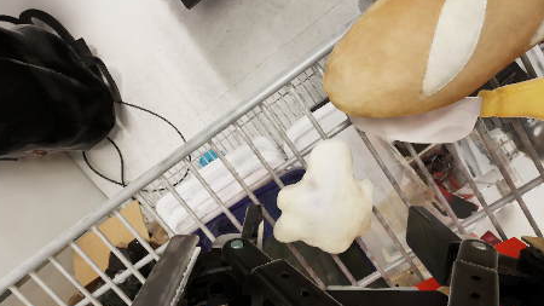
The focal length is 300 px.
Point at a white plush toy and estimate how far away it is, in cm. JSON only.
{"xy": [333, 223], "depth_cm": 16.5}
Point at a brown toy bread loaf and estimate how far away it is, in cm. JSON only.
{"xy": [458, 34], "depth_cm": 12.1}
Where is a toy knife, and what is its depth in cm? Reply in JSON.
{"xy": [435, 127], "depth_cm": 17.8}
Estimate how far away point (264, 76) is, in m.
0.888
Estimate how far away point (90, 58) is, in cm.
79.8
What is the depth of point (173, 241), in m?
0.108
